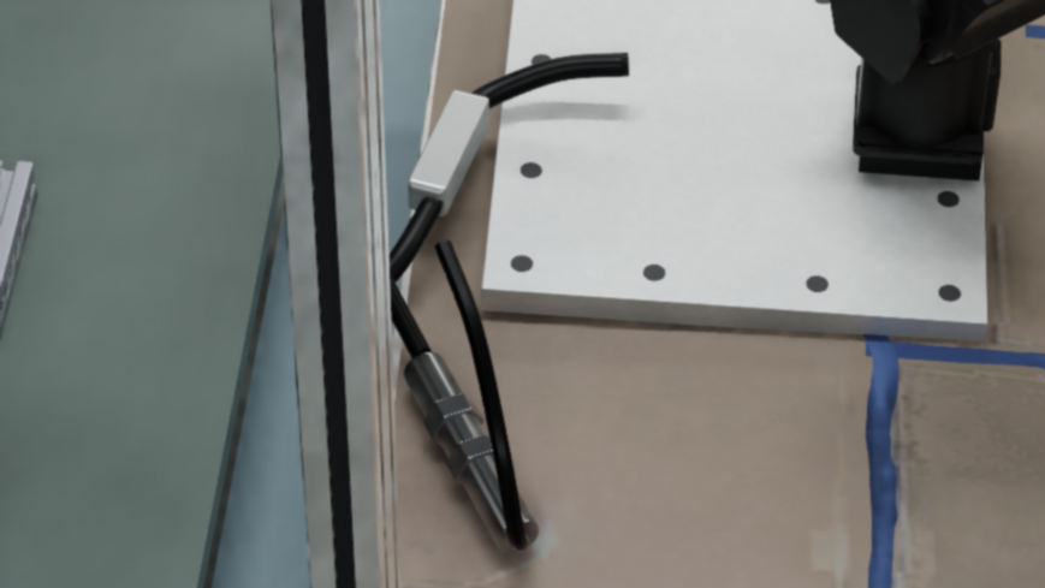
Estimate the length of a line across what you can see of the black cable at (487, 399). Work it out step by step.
Actual span ≈ 14.4 cm
Endpoints: (447, 240), (525, 549)
Apparent span = √((525 − 447)² + (549 − 240)²) = 319 px
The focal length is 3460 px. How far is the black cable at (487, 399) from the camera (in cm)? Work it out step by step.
Distance = focal length × actual span / apparent span = 3460 × 14.4 / 319 = 156.2 cm
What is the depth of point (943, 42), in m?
1.640
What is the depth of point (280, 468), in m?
2.154
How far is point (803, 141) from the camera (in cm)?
176.2
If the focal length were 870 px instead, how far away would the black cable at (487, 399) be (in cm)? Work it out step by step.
Distance = focal length × actual span / apparent span = 870 × 14.4 / 319 = 39.3 cm
